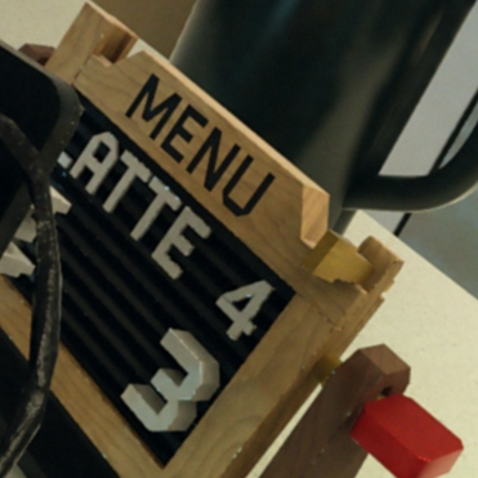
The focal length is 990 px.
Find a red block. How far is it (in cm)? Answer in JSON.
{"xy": [420, 441], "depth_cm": 28.5}
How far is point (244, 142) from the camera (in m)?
0.33
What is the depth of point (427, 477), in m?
0.28
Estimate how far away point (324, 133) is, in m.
0.51
